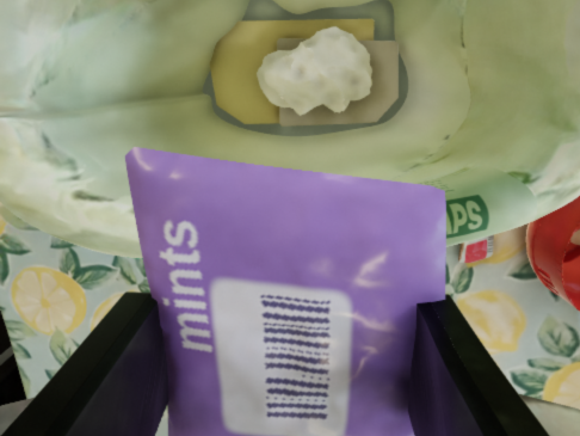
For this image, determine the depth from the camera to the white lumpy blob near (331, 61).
301 mm
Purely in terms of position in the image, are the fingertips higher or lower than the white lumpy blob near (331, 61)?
Lower
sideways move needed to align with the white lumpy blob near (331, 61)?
21 mm to the right
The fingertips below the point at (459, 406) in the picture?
No
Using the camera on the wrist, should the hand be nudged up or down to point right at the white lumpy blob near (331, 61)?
Up
